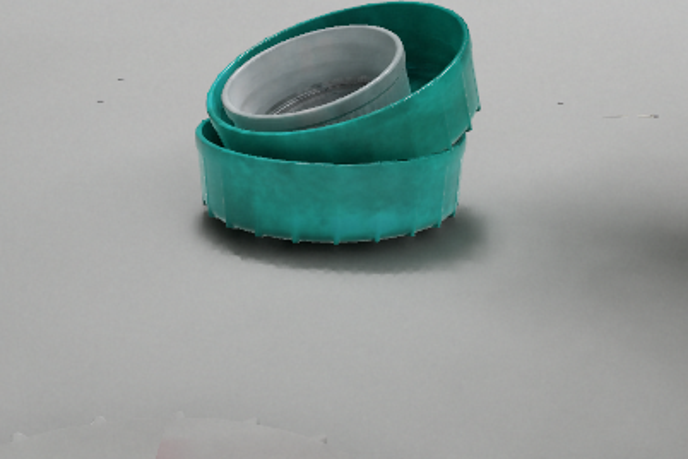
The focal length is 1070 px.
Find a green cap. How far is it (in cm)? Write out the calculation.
Pixel: (252, 182)
Edges: (200, 177), (459, 191)
Span in the image = √((459 − 200)² + (191 − 177)²) = 259 px
True span ≈ 3.8 cm
Depth = focal length × true span / span in the image = 1070 × 3.8 / 259 = 15.7 cm
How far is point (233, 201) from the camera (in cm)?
15.0
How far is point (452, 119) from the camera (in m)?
0.152
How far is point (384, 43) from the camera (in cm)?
16.3
